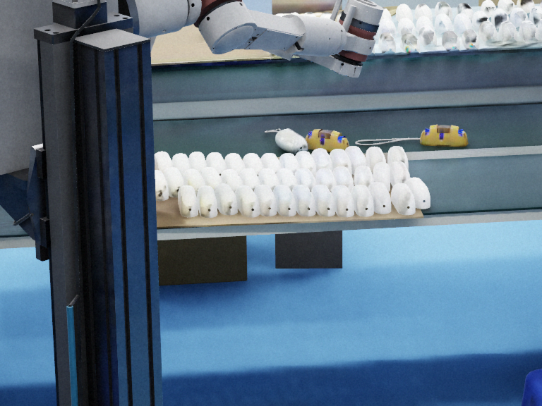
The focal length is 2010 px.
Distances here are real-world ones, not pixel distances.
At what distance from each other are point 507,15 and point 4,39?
7.093 feet

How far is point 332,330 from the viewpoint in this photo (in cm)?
498.5

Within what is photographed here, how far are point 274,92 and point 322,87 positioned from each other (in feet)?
0.371

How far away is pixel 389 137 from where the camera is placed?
4079mm

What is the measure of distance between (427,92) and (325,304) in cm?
95.7

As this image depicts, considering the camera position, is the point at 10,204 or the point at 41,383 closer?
the point at 10,204

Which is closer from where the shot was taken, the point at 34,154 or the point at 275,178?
the point at 34,154

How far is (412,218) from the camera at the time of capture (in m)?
3.637

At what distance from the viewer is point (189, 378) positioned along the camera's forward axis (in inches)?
186.26

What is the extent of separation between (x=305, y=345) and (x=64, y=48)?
220.2cm

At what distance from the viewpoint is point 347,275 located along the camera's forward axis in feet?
17.513

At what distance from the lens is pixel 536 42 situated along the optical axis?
4722 mm

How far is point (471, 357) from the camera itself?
482.4cm

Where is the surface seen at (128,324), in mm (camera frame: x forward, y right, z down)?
(2906, -206, 176)

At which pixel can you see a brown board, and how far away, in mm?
(168, 218), 3608 mm

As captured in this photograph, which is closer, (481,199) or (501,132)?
(481,199)

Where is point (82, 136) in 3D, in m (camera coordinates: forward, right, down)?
(2.844, -0.268, -0.095)

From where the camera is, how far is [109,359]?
292.7 centimetres
